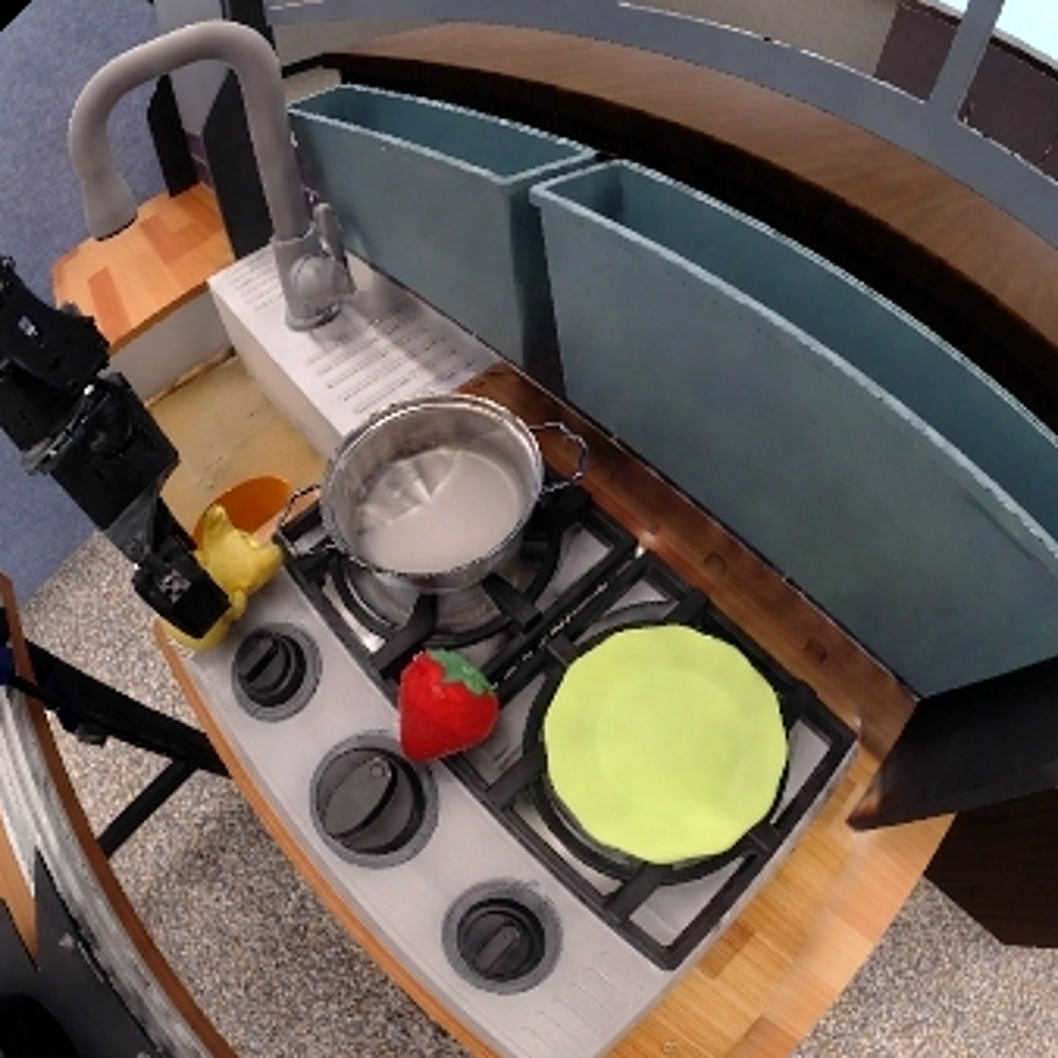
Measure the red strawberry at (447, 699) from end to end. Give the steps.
True span ≈ 3.8 cm
Opposite edges: (447, 651), (447, 753)
Span in pixels = 753 - 651 = 102 px
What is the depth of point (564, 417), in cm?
33.3
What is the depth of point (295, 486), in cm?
40.0
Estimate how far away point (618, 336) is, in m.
0.21
